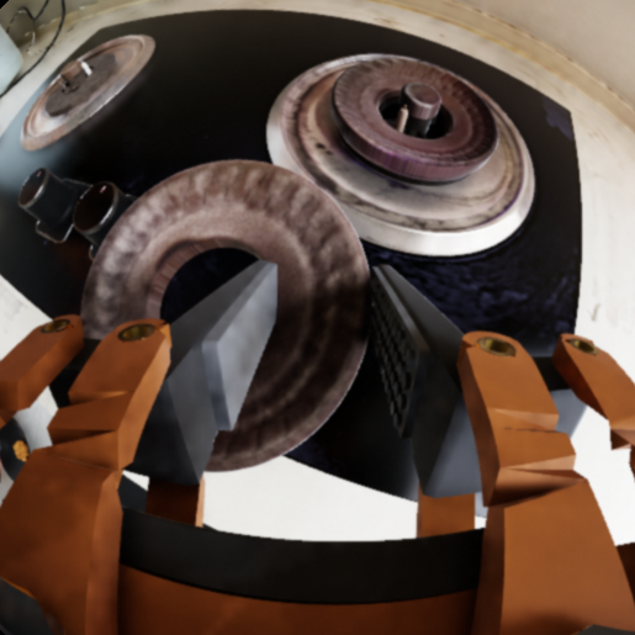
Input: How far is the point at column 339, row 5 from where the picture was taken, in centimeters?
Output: Seen from the camera, the point at column 339, row 5 lies at a depth of 25.1 centimeters.
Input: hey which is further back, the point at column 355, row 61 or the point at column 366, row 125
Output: Of the point at column 355, row 61 and the point at column 366, row 125, the one sitting further away is the point at column 355, row 61.
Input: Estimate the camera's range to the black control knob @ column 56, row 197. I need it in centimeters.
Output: The black control knob @ column 56, row 197 has a depth from the camera of 16.4 centimeters.
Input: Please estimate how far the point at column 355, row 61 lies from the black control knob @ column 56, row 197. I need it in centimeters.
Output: A straight line from the point at column 355, row 61 to the black control knob @ column 56, row 197 would be 27.3 centimeters long.
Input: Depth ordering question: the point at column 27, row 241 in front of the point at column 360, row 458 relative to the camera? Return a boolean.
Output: False
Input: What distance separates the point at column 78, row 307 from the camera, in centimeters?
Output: The camera sees the point at column 78, row 307 at a depth of 17.3 centimeters.
